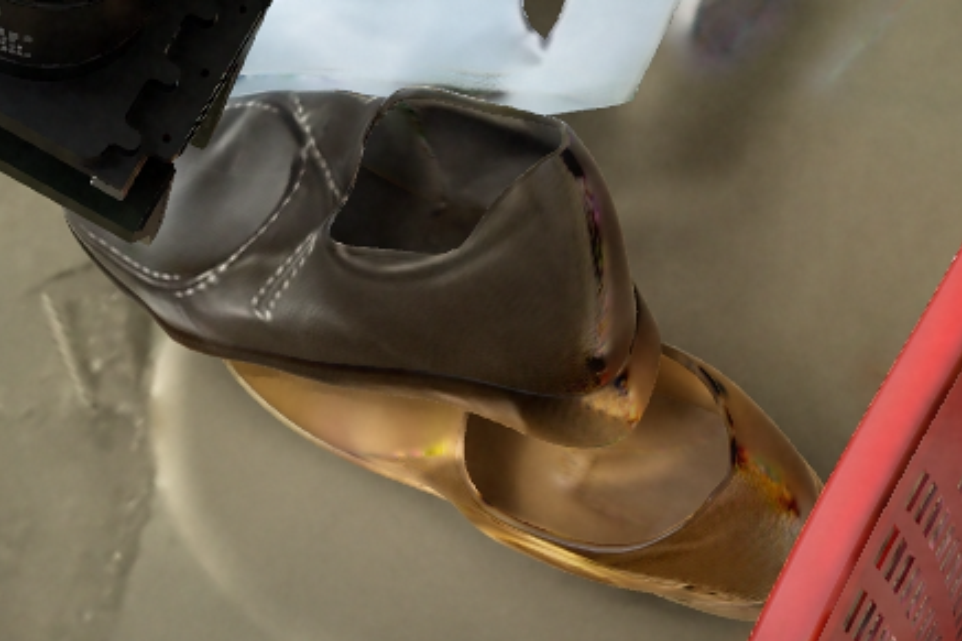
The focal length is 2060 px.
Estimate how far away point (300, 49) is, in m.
0.800
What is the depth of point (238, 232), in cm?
77.6
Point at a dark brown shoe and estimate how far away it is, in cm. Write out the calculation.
Position in the image: (375, 212)
Edge pixels: (335, 385), (412, 86)
Size in pixels = √((412 - 335)² + (385 - 86)²) = 309 px
Real size ≈ 11.5 cm
Depth = focal length · real size / size in pixels = 2060 · 11.5 / 309 = 76.7 cm
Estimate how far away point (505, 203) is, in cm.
67.2
